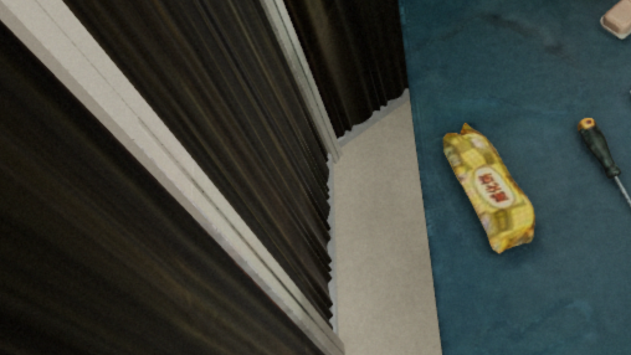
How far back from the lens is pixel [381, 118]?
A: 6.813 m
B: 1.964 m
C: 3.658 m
B
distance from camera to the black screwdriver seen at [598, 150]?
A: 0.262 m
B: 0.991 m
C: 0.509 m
B
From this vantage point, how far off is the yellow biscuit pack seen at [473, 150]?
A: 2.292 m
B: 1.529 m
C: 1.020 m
C
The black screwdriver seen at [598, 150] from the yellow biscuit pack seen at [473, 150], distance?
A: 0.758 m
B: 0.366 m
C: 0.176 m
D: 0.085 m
C
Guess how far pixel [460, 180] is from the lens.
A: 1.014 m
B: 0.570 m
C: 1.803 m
A
